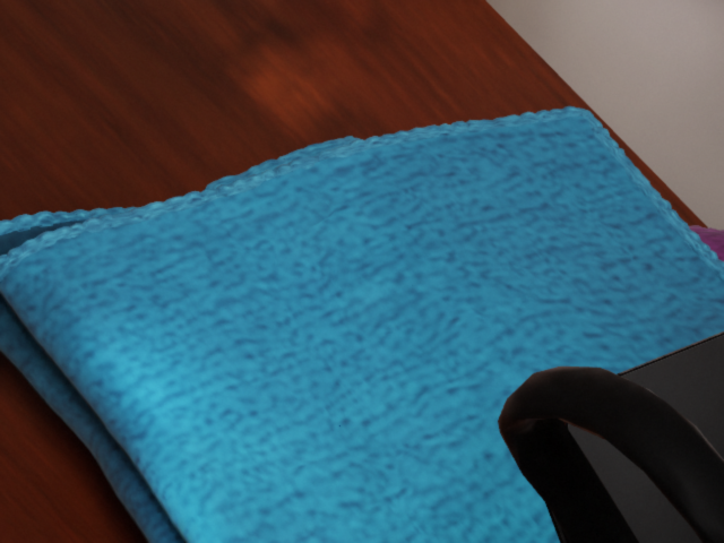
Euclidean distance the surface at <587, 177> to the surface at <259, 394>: 9.9 centimetres.
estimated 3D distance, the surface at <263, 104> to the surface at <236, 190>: 11.8 centimetres.
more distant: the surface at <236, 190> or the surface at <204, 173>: The surface at <204, 173>.
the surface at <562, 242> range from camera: 55.1 centimetres.
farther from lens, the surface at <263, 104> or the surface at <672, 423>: The surface at <263, 104>.
